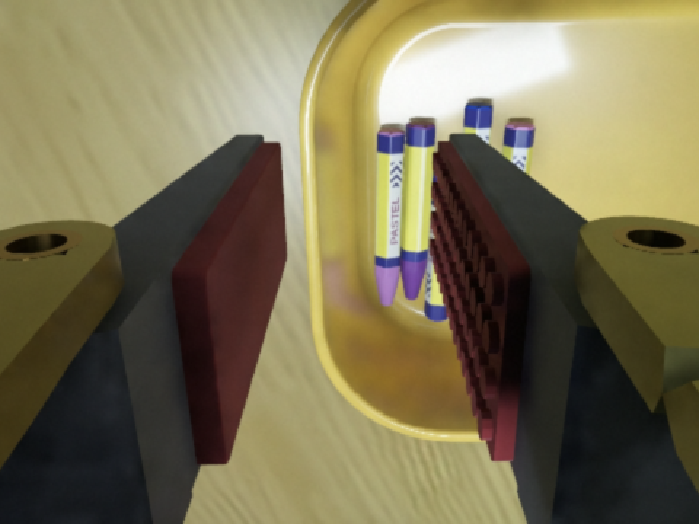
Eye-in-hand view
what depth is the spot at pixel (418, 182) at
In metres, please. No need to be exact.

0.24 m.

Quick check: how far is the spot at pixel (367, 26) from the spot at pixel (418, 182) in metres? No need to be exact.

0.07 m.

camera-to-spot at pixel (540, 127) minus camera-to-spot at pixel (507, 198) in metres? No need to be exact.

0.17 m.

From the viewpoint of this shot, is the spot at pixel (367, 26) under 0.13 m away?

No.

